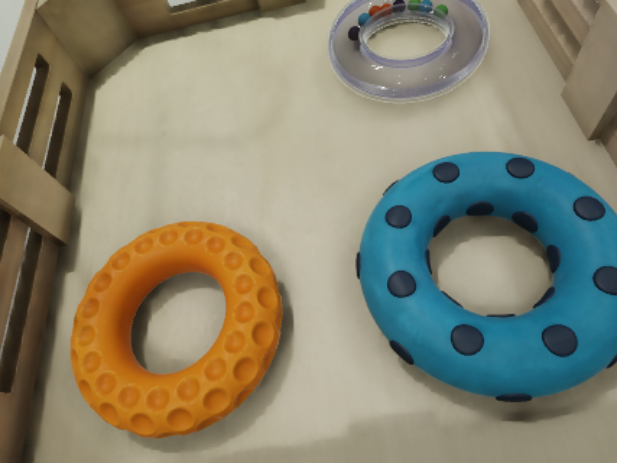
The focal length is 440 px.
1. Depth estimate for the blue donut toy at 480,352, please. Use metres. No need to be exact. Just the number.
0.14
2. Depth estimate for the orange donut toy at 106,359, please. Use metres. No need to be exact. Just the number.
0.16
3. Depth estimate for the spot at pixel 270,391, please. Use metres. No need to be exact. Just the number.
0.17
